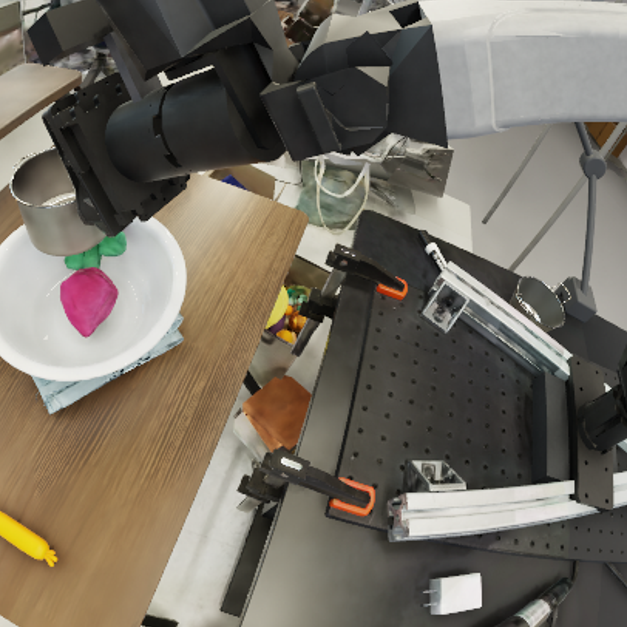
Estimate the distance that separates the white charger at 464,598 and point 352,440. A rough figure will do.
Approximately 19cm.
How far back from the fork at 31,542 is the white charger at 464,598 along the optical axis? A rough figure will do.
Approximately 5cm.
What is the depth value of point 192,487? A rough figure will do.
Approximately 37cm.
What depth does the camera see point 423,50 at? A rough figure will do.
Approximately 14cm.
Point 138,599 or point 462,565, which one's closer?
Point 138,599.
distance camera point 352,440
A rough figure will do.
Approximately 40cm.
How far does point 612,549 lie from the point of view of this shot? A rough figure will do.
Approximately 40cm.
Tell me if point 138,133 is nearer to the camera than 10cm. (Y/N)
N.
